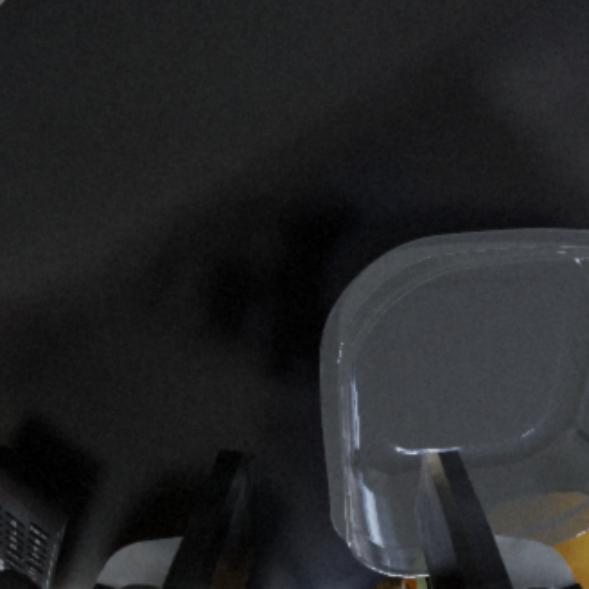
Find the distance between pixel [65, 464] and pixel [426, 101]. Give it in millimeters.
approx 174 mm
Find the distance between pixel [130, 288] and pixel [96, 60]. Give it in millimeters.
approx 64 mm
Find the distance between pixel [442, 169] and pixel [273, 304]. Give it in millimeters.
approx 54 mm
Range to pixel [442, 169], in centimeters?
That's 9.0 cm.
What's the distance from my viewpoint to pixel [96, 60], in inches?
About 3.5 in.
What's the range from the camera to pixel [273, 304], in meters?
Pixel [273, 304] sits about 0.104 m away.
